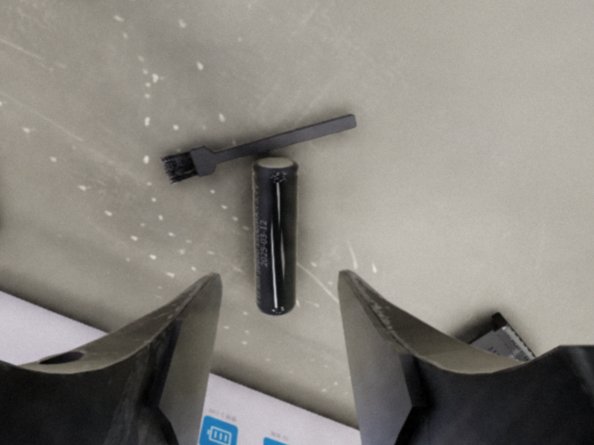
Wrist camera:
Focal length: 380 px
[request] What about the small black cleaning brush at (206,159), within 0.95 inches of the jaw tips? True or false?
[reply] false
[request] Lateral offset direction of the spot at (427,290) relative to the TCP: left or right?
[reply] It's right for the spot at (427,290).
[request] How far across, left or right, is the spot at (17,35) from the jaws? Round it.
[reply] Just about 4 inches left.
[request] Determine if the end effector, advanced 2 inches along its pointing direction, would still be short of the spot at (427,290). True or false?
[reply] false
